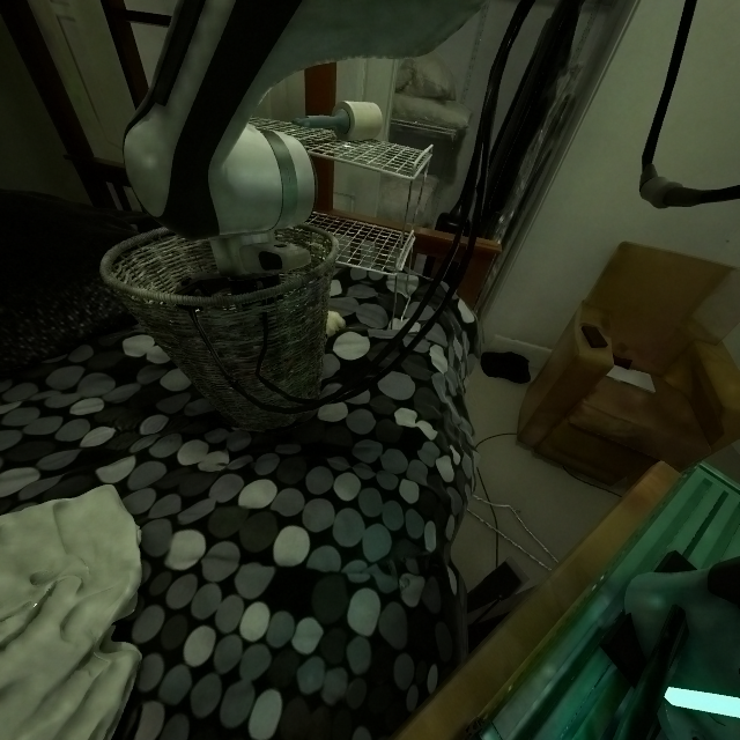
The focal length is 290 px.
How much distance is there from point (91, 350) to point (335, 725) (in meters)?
0.691

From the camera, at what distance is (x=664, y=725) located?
0.245 metres

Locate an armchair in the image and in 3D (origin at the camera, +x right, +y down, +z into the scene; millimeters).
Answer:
(648, 328), at (1232, -182, 1270)

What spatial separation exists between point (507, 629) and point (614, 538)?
0.715 feet

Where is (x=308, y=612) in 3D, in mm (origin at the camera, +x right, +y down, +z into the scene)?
(-69, 269, 318)

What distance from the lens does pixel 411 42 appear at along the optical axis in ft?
0.587

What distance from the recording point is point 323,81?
74.6cm

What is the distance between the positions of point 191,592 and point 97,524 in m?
0.135

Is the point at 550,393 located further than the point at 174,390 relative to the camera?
Yes

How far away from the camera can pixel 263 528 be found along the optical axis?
1.164ft

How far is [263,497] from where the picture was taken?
0.387 meters

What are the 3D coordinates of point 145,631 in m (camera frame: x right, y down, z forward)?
(-0.228, 0.265, 0.291)

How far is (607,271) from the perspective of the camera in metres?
1.252

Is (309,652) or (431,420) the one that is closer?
(309,652)

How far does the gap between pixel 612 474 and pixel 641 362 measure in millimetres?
535

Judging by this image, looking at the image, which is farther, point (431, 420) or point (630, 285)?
point (630, 285)

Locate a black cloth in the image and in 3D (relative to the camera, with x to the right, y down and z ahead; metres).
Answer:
(508, 369), at (0.901, -0.004, 1.870)

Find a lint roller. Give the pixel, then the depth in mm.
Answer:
(367, 125), 601 mm

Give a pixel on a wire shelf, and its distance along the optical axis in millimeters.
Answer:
[379,170], 501 millimeters

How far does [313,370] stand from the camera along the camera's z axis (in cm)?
45.3

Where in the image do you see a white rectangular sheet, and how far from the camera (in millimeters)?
(637, 379), 1269 millimeters

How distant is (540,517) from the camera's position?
48.27 inches
